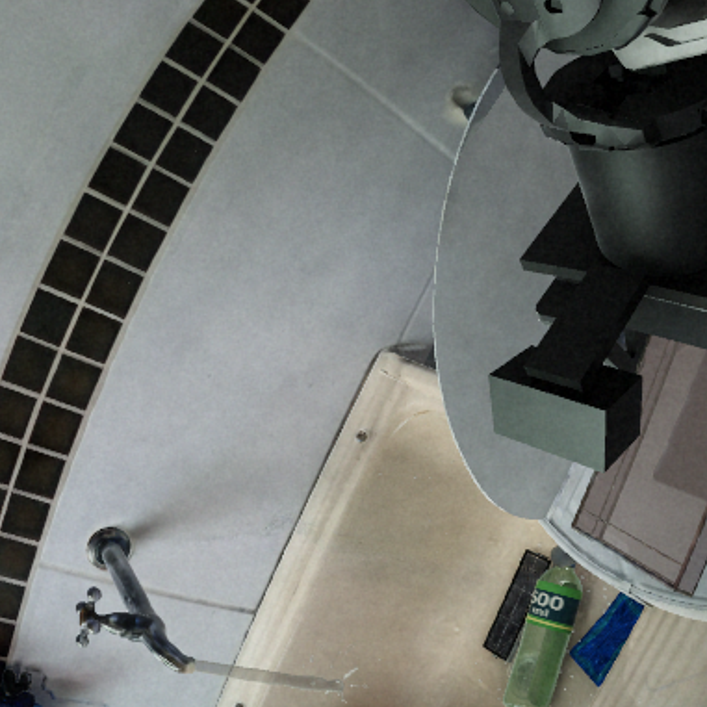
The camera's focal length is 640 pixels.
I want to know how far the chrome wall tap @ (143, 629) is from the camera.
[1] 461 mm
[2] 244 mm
[1]
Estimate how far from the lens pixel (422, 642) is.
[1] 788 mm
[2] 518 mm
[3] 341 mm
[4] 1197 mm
[1]
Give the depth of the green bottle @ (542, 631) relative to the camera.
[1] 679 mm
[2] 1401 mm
[1]
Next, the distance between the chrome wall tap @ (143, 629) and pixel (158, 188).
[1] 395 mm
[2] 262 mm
[1]
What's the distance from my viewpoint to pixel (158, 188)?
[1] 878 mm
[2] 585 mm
[2]
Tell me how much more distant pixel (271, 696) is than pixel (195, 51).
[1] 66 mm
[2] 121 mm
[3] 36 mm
[2]
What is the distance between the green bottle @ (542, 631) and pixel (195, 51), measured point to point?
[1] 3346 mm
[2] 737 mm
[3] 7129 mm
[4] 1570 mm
[2]
